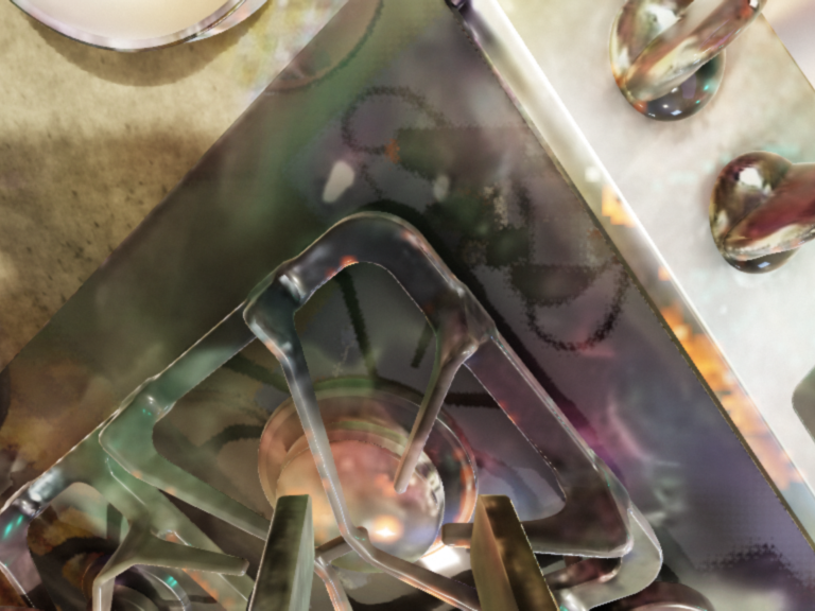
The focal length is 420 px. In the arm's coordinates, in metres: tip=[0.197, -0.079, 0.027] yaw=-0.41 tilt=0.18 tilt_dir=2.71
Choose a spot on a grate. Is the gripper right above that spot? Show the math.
Grate: at (606, 534)
Where the gripper would land: (421, 320)
Gap right in the image ≈ 0.078 m
Gap up in the image ≈ -0.064 m
Image right, in the arm's axes = (cos(yaw), sin(yaw)) = (cos(-0.41), sin(-0.41)) = (0.917, -0.399)
Image up, in the arm's axes = (-sin(yaw), cos(yaw)) = (0.399, 0.917)
Move = gap right · image right + gap up · image up = 0.078 · (0.917, -0.399) + (-0.064) · (0.399, 0.917) = (0.046, -0.090) m
Goal = tip + move = (0.197, -0.079) + (0.046, -0.090) = (0.243, -0.169) m
Length of the move = √(0.046² + (-0.090)²) = 0.101 m
Lined up (within 0.02 m)? 0.101 ≥ 0.02, so no
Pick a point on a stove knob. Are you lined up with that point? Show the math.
Stove knob: at (762, 192)
Where the gripper would land: (421, 320)
Gap right in the image ≈ 0.130 m
Gap up in the image ≈ 0.062 m
Image right, in the arm's axes = (cos(yaw), sin(yaw)) = (cos(-0.41), sin(-0.41)) = (0.917, -0.399)
Image up, in the arm's axes = (-sin(yaw), cos(yaw)) = (0.399, 0.917)
Move = gap right · image right + gap up · image up = 0.130 · (0.917, -0.399) + 0.062 · (0.399, 0.917) = (0.144, 0.005) m
Goal = tip + move = (0.197, -0.079) + (0.144, 0.005) = (0.341, -0.074) m
Length of the move = √(0.144² + 0.005²) = 0.144 m
Lined up (within 0.02 m)? 0.144 ≥ 0.02, so no
